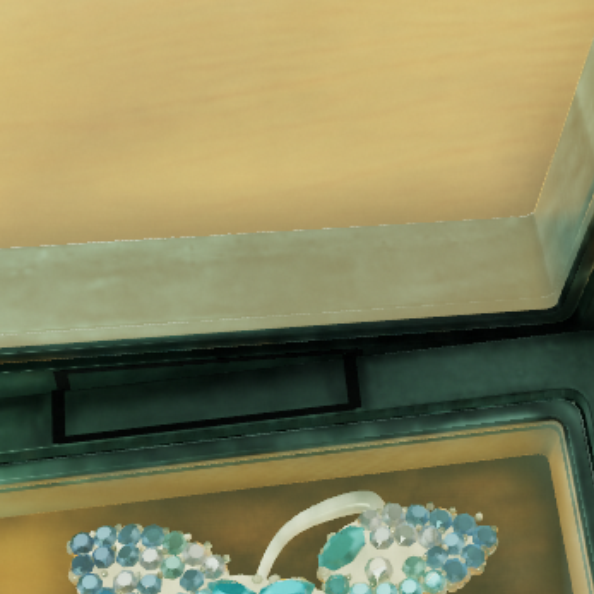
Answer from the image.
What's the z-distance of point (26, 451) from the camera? 102 mm
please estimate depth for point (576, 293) 100 mm
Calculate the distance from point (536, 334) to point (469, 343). 5 mm
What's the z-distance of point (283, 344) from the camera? 103 mm
